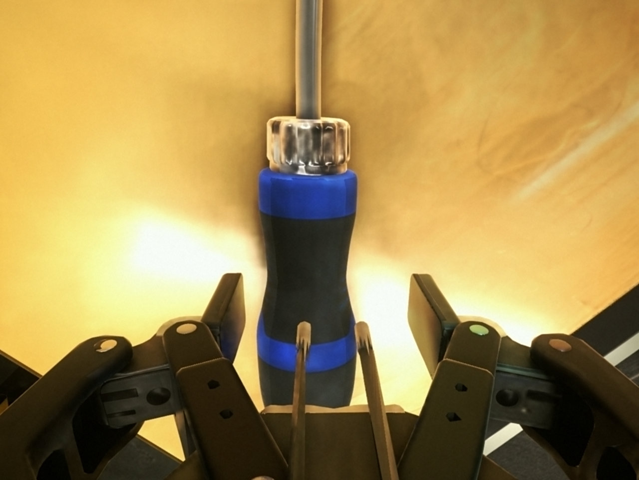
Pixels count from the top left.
Operator: The spot at pixel <466, 280> is less than 9.1 centimeters from camera, true? (yes/no)
Robot: No
Operator: Is the spot at pixel <577, 475> more remote from the camera than the spot at pixel <385, 78>? (yes/no)
Robot: No
Operator: Please tell me the depth of the spot at pixel <99, 363> as seen from the camera. Tell me briefly.
Robot: The depth is 9.8 centimeters.
